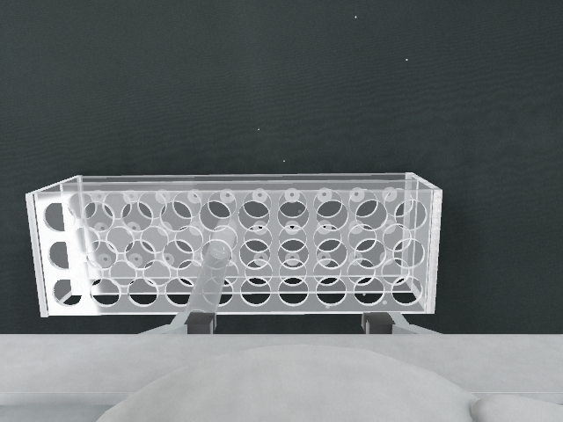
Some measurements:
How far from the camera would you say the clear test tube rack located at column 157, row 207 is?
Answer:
30.4 centimetres.
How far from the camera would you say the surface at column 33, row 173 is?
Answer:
37.4 centimetres.
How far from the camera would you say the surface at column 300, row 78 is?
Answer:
35.7 centimetres.
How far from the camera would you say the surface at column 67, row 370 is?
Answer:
12.1 centimetres.
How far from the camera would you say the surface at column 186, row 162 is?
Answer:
37.1 centimetres.
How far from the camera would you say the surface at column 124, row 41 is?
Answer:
35.2 centimetres.
